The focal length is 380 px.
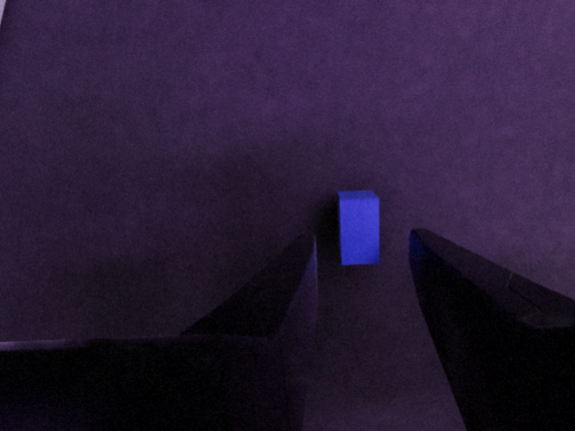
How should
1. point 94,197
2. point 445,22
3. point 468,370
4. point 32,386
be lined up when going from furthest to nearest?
1. point 94,197
2. point 445,22
3. point 468,370
4. point 32,386

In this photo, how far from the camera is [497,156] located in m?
0.13

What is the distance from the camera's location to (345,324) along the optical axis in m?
0.15

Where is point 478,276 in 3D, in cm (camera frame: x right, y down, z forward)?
(3.7, 1.2, 7.1)

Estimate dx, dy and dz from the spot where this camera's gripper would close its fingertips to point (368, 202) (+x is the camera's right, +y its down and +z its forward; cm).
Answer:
(0.3, -1.4, 0.5)

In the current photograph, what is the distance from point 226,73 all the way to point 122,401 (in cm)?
11.7

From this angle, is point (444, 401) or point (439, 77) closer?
point (439, 77)

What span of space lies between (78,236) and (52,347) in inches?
5.08

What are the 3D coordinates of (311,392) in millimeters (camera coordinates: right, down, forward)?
(11, 75, 162)

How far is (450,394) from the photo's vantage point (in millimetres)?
157

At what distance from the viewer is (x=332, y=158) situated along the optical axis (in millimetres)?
139

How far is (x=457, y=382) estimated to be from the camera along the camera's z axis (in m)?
0.08

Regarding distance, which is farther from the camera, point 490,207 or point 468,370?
point 490,207

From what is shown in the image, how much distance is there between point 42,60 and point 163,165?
0.05 meters

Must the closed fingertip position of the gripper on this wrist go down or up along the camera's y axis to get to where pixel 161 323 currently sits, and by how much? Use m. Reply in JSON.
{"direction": "down", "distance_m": 0.034}

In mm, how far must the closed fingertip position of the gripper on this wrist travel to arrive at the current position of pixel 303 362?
40

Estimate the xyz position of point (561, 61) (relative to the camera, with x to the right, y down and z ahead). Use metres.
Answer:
(0.095, -0.054, 0.125)

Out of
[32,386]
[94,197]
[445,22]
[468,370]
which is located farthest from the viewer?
[94,197]

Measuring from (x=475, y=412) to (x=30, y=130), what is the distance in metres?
0.16

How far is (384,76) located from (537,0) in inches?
2.20

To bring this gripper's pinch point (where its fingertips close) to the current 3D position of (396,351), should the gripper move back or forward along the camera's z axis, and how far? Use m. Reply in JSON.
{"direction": "forward", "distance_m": 0.045}

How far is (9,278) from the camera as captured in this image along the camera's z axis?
0.525ft

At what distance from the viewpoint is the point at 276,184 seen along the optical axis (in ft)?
0.47

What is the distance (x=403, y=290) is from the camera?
0.15 meters

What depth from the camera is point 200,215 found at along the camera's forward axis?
0.15 metres

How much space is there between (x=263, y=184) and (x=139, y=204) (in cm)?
4.7

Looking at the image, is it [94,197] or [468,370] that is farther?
[94,197]
